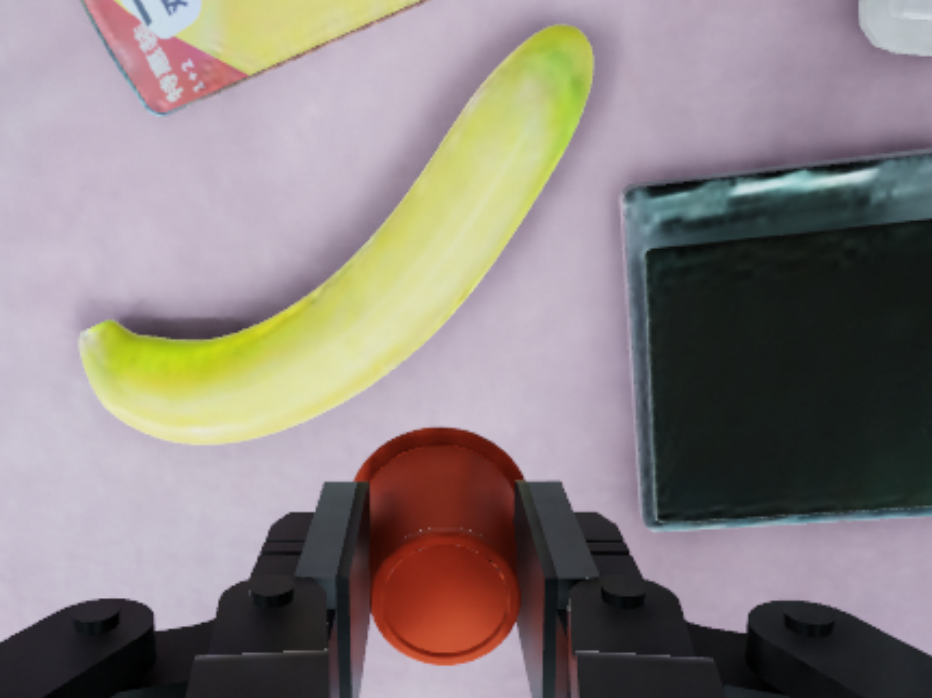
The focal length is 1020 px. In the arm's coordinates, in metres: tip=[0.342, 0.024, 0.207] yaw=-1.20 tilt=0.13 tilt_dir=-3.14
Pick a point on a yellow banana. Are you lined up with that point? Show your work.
Yellow banana: at (476, 178)
Spot straight below the gripper: (458, 271)
Gap right in the image ≈ 0.006 m
Gap up in the image ≈ 0.029 m
Image right, in the arm's axes = (cos(yaw), sin(yaw)) = (cos(-1.20), sin(-1.20)) = (0.362, -0.932)
Image up, in the arm's axes = (-sin(yaw), cos(yaw)) = (0.932, 0.362)
Move = gap right × image right + gap up × image up = 0.006 × (0.362, -0.932) + 0.029 × (0.932, 0.362) = (0.029, 0.005) m
New position = tip + move = (0.342, 0.024) + (0.029, 0.005) = (0.371, 0.029) m
Distance to move = √(0.029² + 0.005²) = 0.029 m
Lined up (within 0.02 m)? 0.029 ≥ 0.02, so no
